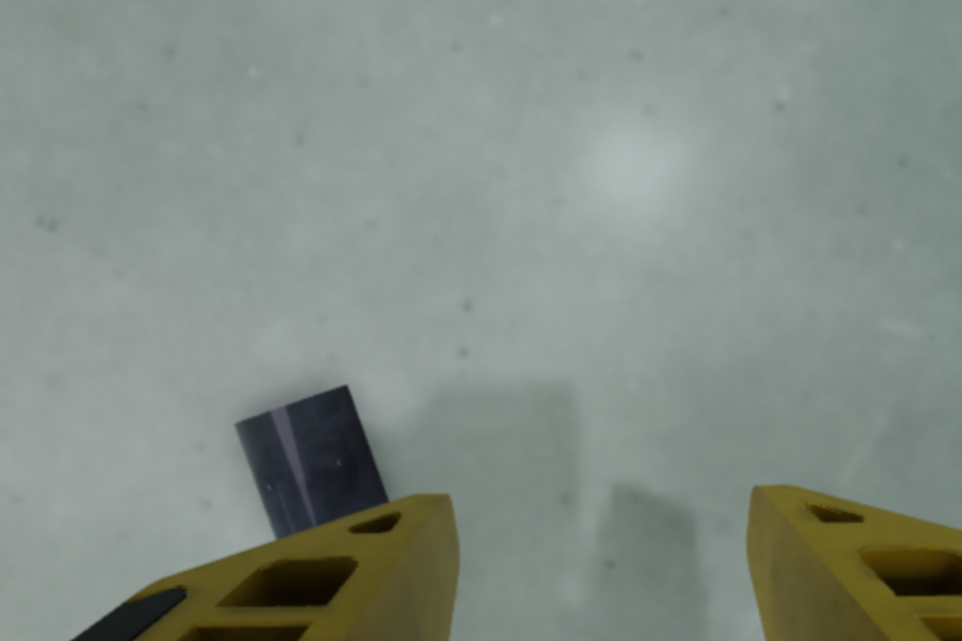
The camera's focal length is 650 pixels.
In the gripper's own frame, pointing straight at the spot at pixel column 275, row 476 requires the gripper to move down.
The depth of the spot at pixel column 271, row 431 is 168 mm.
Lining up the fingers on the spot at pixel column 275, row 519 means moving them 83 mm left and 57 mm down.
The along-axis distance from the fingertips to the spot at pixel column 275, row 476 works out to 58 mm.
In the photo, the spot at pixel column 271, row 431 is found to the left of the gripper.
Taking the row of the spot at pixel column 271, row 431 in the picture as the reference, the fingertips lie below it.
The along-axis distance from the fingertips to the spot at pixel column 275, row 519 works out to 55 mm.
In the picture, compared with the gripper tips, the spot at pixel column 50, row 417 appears higher.
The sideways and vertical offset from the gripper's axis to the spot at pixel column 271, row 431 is 82 mm left and 34 mm down.
